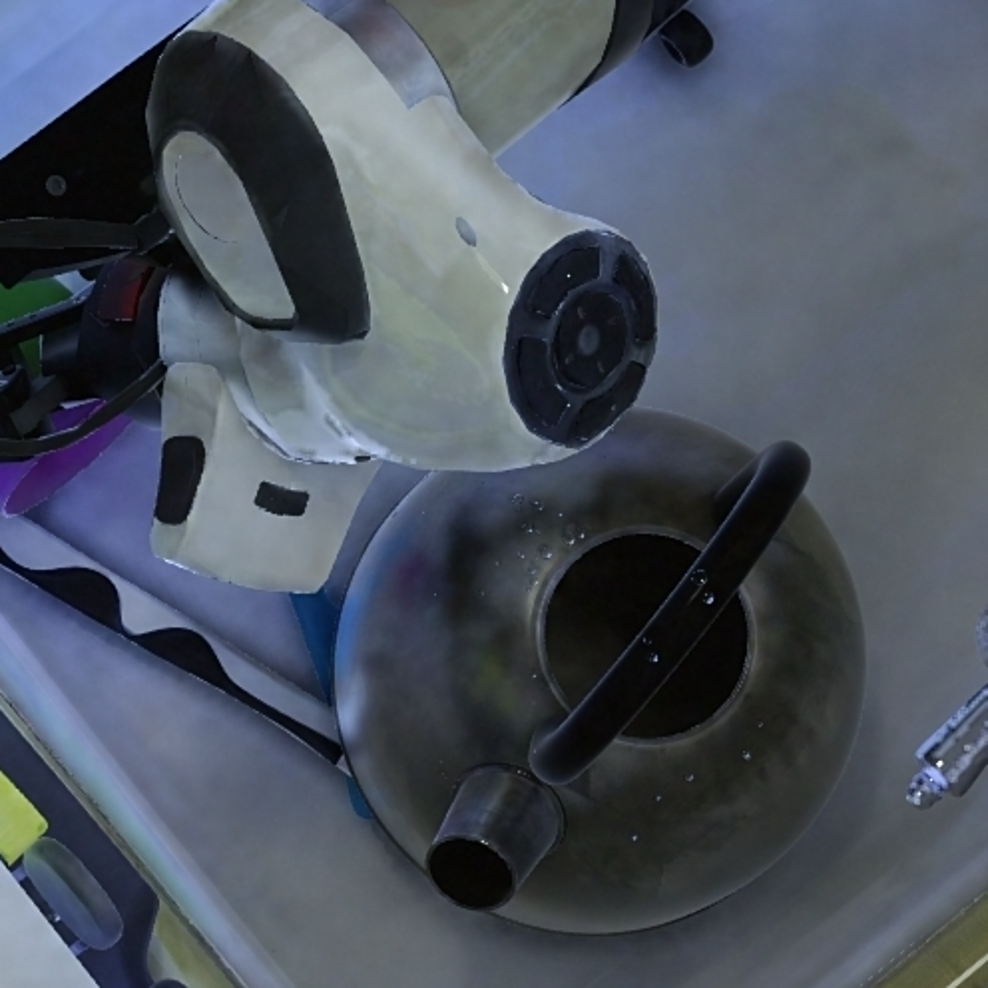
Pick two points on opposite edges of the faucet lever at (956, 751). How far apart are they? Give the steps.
True size: about 1.9 cm
Endpoints: (936, 731), (979, 774)
Size in pixels = sqrt((979 - 936)^2 + (774 - 731)^2) = 61 px
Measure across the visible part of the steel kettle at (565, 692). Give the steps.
True size: about 19.6 cm
Endpoints: (346, 763), (858, 598)
Size in pixels = sqrt((858 - 346)^2 + (763 - 598)^2) = 538 px
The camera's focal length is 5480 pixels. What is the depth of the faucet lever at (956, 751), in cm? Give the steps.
Depth = focal length * true size / size in pixels = 5480 * 1.9 / 61 = 170.7 cm
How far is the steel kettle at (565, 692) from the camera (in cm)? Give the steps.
Depth = focal length * true size / size in pixels = 5480 * 19.6 / 538 = 199.6 cm
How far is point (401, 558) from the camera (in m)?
1.95
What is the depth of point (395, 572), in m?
1.95
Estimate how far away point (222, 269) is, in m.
1.75
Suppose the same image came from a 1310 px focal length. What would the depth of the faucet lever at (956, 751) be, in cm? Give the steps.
Depth = focal length * true size / size in pixels = 1310 * 1.9 / 61 = 40.8 cm
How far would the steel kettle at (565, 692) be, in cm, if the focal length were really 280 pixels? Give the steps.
Depth = focal length * true size / size in pixels = 280 * 19.6 / 538 = 10.2 cm
